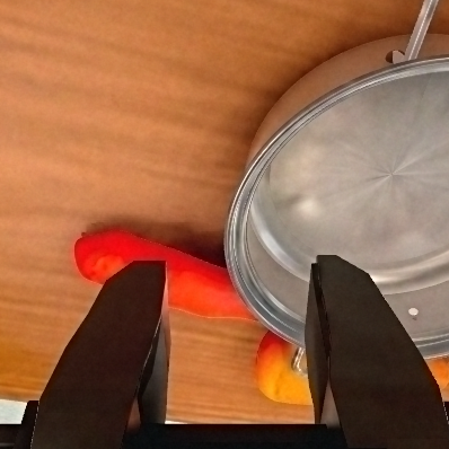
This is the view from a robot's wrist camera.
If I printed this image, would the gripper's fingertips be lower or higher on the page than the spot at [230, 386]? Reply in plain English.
The gripper's fingertips are higher in the image.
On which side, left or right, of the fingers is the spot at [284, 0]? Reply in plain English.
To center on the spot at [284, 0], the arm must translate right.
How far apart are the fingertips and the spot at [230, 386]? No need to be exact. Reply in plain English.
The spot at [230, 386] sits 11 centimetres from the gripper's fingertips.
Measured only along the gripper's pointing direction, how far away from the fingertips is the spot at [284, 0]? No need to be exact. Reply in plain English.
In the pointing direction, the distance still to close between the jaws and the spot at [284, 0] is 5 centimetres.
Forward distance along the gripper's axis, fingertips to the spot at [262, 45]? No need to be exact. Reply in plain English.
The axial distance from the jaws to the spot at [262, 45] is 5 centimetres.
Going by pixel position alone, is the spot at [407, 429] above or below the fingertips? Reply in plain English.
The spot at [407, 429] appears below the fingertips in the picture.
